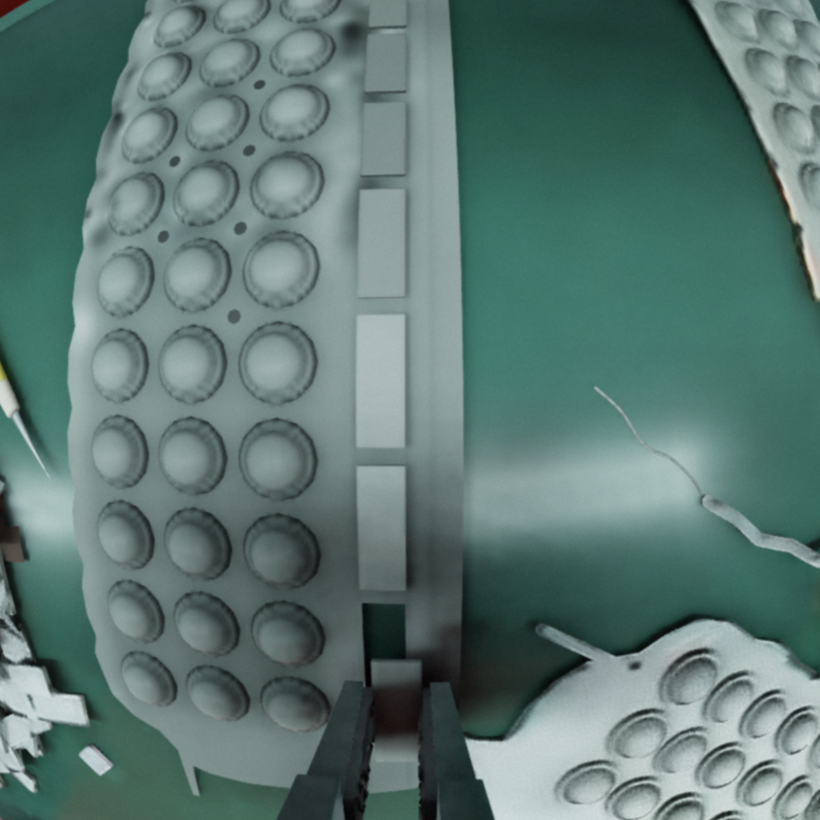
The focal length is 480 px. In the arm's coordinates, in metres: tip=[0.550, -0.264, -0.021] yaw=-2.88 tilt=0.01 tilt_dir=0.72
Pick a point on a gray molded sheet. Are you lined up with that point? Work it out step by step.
Gray molded sheet: at (166, 523)
Spot straight below the gripper: (399, 681)
Gap right in the image ~ -0.061 m
Gap up in the image ~ 0.042 m
Image right, in the arm's axes = (cos(yaw), sin(yaw)) = (cos(-2.88), sin(-2.88)) = (-0.966, -0.259)
Image up, in the arm's axes = (-sin(yaw), cos(yaw)) = (0.259, -0.966)
Move = gap right * image right + gap up * image up = -0.061 * (-0.966, -0.259) + 0.042 * (0.259, -0.966) = (0.070, -0.025) m
New position = tip + move = (0.550, -0.264) + (0.070, -0.025) = (0.620, -0.289) m
Distance to move = sqrt(0.070**2 + (-0.025)**2) = 0.074 m
Lined up (within 0.02 m)? 0.074 >= 0.02, so no
